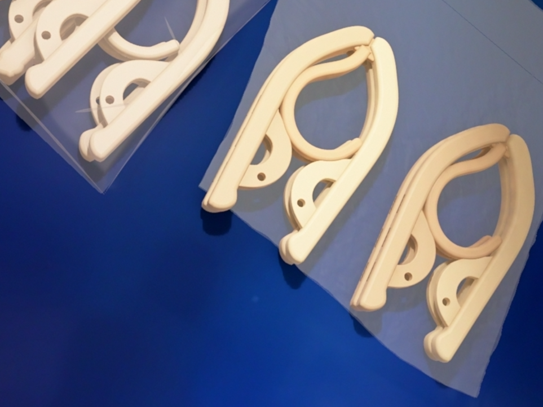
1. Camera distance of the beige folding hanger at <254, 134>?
48.4 cm
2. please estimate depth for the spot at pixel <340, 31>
50.8 cm
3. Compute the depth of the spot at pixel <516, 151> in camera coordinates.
51.9 cm
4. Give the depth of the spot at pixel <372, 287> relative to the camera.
48.3 cm
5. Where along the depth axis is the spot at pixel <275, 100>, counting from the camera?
49.1 cm
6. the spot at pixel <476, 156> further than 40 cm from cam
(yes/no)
yes
